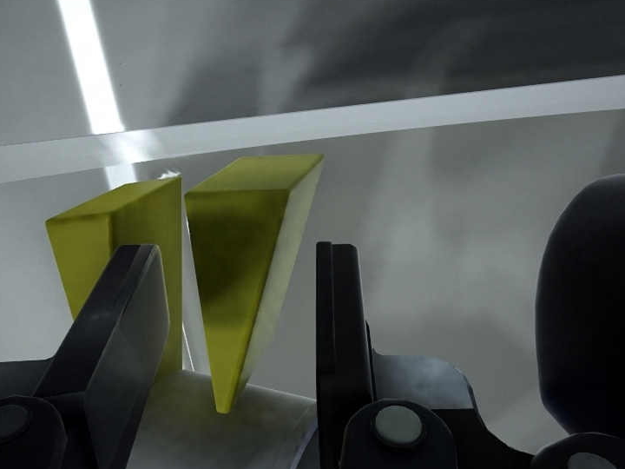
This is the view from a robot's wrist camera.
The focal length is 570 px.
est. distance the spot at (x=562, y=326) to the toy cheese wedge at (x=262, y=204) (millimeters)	52
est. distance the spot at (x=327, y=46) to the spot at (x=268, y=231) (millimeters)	46
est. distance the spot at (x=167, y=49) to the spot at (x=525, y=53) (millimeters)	76
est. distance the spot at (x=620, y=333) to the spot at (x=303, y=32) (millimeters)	83
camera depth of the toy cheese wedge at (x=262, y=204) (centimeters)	10
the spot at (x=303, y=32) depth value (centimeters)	12
